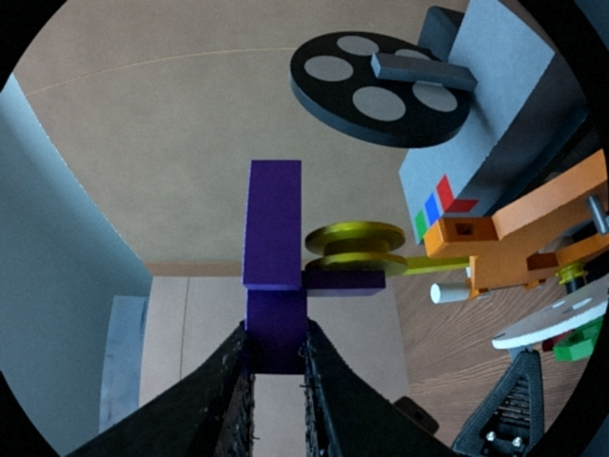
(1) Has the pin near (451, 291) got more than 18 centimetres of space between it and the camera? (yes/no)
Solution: yes
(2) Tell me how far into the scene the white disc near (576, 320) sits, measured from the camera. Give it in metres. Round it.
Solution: 0.09 metres
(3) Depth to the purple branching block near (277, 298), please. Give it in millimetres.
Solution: 87 millimetres
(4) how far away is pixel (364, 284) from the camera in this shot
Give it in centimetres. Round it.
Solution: 9 centimetres
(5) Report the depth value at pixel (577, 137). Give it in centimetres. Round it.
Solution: 11 centimetres
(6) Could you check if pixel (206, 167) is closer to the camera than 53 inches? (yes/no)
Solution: yes
